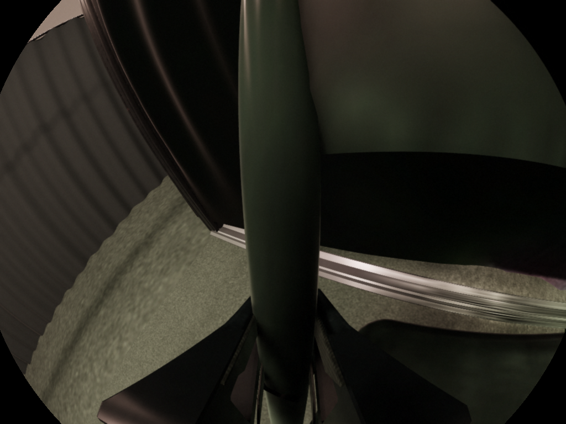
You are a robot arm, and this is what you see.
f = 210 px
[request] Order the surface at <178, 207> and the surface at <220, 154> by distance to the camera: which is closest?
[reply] the surface at <220, 154>
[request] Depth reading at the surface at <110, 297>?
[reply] 902 millimetres
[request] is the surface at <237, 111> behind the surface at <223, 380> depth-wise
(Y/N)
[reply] Y
